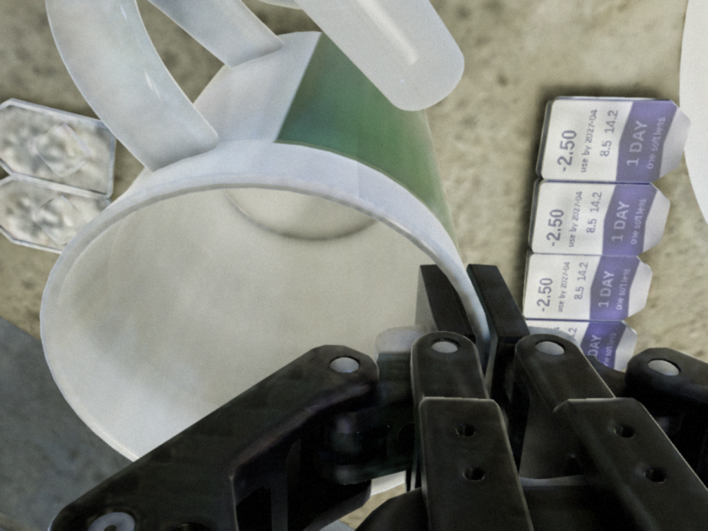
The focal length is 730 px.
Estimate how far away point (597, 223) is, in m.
0.26
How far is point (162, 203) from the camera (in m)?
0.20
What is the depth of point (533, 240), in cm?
26.1
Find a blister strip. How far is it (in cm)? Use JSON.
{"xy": [590, 250], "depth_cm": 26.2}
